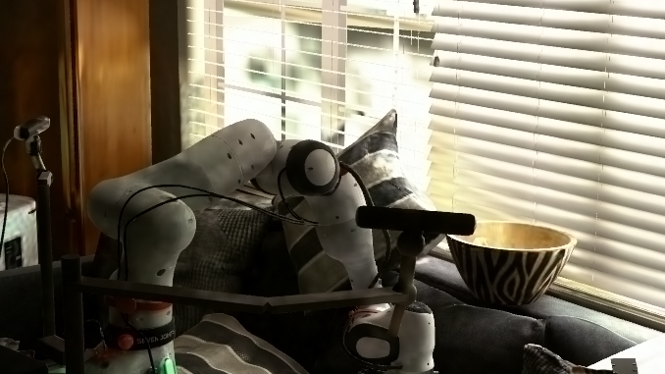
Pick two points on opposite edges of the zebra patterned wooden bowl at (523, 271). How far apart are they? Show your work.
Physical size ≈ 26.0 cm
Edge pixels: (454, 263), (566, 263)
Size in pixels = 566 - 454 = 112 px
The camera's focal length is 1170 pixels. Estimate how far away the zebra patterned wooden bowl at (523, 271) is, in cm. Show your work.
Depth = focal length · physical size / size in pixels = 1170 · 26.0 / 112 = 271.6 cm
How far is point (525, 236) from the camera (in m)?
2.89
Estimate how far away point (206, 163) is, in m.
2.08
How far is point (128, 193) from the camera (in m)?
2.02
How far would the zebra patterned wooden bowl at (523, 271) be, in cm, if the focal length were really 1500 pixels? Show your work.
Depth = focal length · physical size / size in pixels = 1500 · 26.0 / 112 = 348.2 cm
